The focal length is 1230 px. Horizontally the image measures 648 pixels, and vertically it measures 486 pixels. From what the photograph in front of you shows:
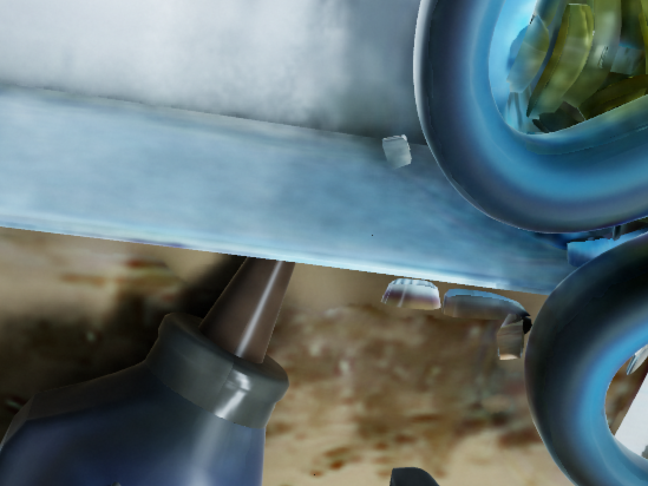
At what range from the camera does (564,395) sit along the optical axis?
0.13 metres

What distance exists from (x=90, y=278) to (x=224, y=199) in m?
0.03

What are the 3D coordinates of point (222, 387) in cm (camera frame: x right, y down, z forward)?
(-1.2, 1.8, 15.0)

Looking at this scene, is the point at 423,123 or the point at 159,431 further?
the point at 159,431

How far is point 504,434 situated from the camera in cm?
17.5

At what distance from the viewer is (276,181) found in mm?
142

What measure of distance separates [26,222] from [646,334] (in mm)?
63

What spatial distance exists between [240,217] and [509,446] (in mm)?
65

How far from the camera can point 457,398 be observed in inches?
6.74

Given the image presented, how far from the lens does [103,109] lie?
0.15 metres

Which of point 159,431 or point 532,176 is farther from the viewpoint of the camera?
point 159,431

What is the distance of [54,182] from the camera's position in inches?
5.20

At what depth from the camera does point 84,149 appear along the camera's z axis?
14.1 cm

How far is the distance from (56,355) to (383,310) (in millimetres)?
45

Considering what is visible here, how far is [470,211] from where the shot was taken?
0.14m

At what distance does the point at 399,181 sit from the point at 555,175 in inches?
1.39

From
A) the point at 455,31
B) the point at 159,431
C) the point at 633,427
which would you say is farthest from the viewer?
the point at 633,427

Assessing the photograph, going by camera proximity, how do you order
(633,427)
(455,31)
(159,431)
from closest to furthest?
1. (455,31)
2. (159,431)
3. (633,427)

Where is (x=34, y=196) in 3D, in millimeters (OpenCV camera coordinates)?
(-30, -5, 128)

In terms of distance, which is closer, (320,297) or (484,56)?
(484,56)

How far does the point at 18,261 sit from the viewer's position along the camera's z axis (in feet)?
0.52

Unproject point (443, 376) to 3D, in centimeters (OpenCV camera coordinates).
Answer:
(1.6, 1.8, 16.9)
